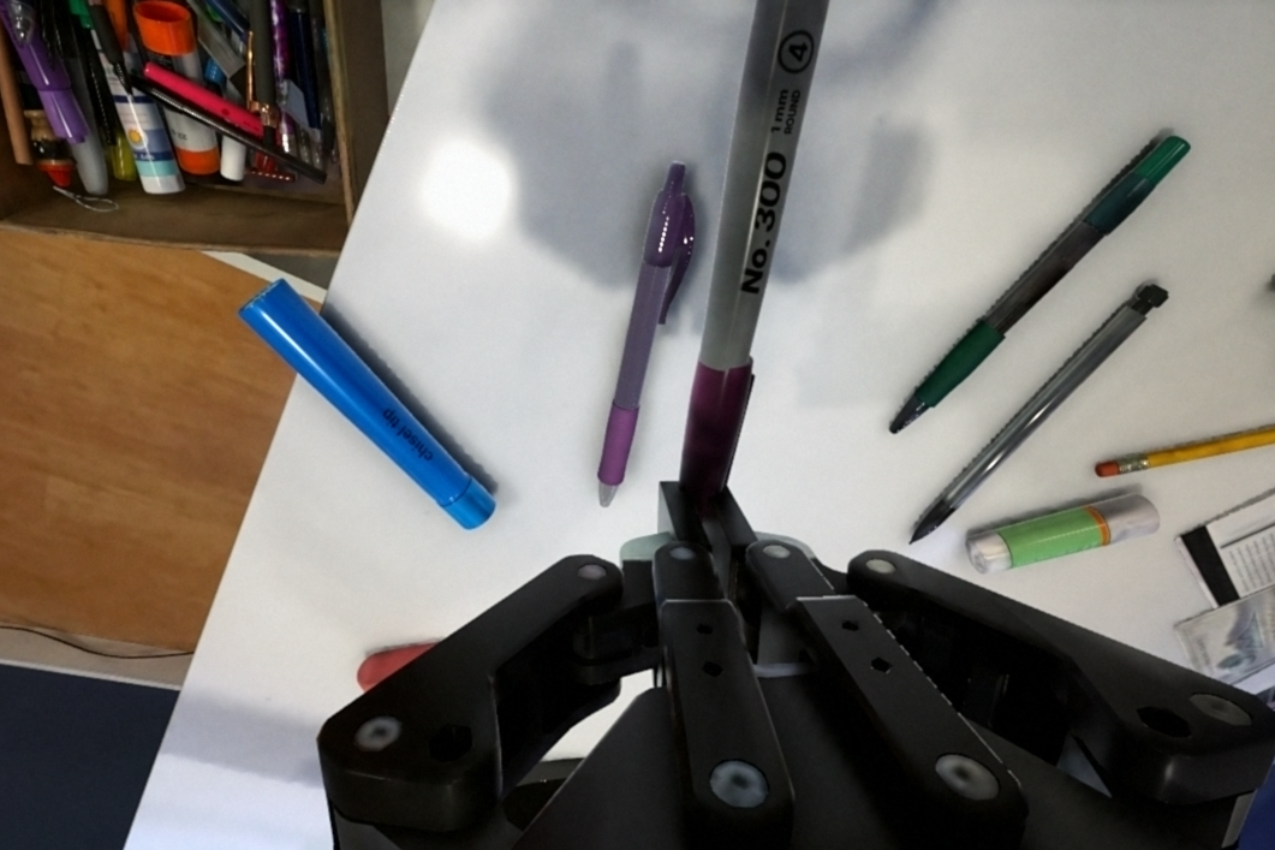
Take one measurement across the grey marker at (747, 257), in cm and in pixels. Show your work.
Real size ≈ 1.1 cm
Endpoints: (715, 251), (772, 262)
Size in the image = √((772 - 715)² + (262 - 251)²) = 58 px
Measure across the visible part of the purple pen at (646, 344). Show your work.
Real size ≈ 13.5 cm
Endpoints: (611, 502), (686, 166)
Size in the image = √((686 - 611)² + (502 - 166)²) = 344 px
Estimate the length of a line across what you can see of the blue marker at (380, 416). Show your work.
Real size ≈ 10.1 cm
Endpoints: (257, 293), (460, 496)
Size in the image = √((460 - 257)² + (496 - 293)²) = 287 px
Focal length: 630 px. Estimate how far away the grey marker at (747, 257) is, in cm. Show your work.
Distance from the camera = focal length × real size / size in the image = 630 × 1.1 / 58 = 11.9 cm
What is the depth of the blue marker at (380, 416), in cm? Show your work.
Distance from the camera = focal length × real size / size in the image = 630 × 10.1 / 287 = 22.2 cm
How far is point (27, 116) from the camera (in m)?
0.36
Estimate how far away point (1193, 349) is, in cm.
26.3
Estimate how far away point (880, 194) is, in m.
0.21
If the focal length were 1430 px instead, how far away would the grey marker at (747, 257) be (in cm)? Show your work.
Distance from the camera = focal length × real size / size in the image = 1430 × 1.1 / 58 = 27.1 cm
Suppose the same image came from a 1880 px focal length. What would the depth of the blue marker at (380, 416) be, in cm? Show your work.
Distance from the camera = focal length × real size / size in the image = 1880 × 10.1 / 287 = 66.2 cm
